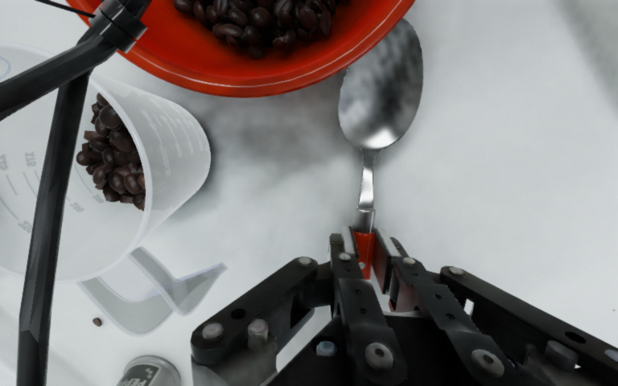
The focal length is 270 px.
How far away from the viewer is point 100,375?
218 millimetres

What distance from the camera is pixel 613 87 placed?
15.4cm

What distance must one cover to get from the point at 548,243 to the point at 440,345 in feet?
0.541

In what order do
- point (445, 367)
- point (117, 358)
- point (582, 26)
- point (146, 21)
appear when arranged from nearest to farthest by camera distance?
point (445, 367) → point (146, 21) → point (582, 26) → point (117, 358)

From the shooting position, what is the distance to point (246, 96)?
0.109m

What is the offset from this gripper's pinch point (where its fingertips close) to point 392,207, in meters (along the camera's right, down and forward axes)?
(0.024, -0.022, 0.011)

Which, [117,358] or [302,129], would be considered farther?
[117,358]

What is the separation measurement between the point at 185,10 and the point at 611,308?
1.107ft

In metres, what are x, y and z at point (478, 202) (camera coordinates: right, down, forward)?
(0.111, 0.006, 0.176)

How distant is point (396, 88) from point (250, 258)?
0.142 meters

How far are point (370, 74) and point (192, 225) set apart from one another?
147mm

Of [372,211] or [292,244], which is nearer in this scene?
[372,211]

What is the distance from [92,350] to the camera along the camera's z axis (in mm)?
212

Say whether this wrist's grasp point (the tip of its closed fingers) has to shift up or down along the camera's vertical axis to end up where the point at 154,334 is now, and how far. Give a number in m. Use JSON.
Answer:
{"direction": "down", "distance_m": 0.078}

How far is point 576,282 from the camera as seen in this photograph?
0.188m

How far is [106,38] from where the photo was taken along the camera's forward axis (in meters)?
0.064

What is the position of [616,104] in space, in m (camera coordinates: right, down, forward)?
(0.182, -0.053, 0.158)

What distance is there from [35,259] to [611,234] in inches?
11.48

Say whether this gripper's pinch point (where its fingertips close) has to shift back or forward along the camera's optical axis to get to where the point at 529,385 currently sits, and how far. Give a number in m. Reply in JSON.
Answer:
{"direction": "back", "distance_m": 0.098}

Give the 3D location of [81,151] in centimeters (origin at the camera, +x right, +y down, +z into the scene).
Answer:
(-12.6, -2.3, 14.8)

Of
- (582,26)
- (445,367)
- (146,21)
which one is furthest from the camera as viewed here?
(582,26)

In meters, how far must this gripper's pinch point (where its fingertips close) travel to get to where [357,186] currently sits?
0.036

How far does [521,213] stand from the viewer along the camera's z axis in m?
0.177

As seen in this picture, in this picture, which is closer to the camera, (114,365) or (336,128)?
(336,128)

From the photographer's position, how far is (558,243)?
182 millimetres

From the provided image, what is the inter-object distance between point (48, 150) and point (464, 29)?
194 mm

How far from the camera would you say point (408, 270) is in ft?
0.379
